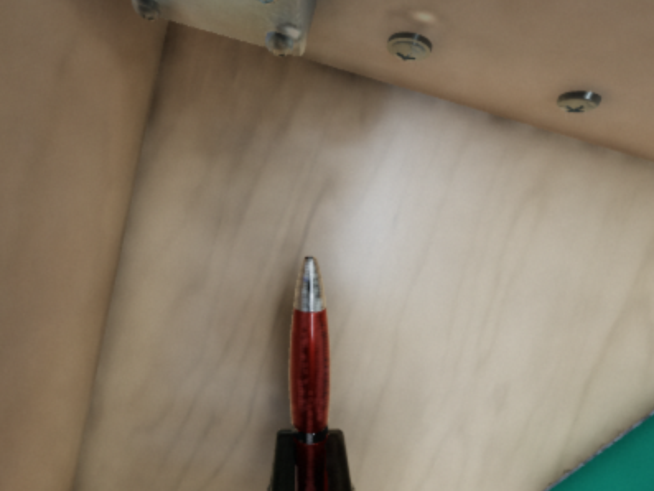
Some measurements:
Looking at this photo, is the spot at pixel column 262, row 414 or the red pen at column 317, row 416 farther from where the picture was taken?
spot at pixel column 262, row 414
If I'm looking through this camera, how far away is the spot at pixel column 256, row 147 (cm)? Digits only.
11.3
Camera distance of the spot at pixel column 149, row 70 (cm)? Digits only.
10.1
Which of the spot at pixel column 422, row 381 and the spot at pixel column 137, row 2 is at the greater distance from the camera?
spot at pixel column 422, row 381
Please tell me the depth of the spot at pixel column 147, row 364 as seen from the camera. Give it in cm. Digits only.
12.4
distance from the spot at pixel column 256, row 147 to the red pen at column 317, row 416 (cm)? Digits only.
9.1
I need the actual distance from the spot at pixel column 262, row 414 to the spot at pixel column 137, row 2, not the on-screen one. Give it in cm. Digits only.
13.8
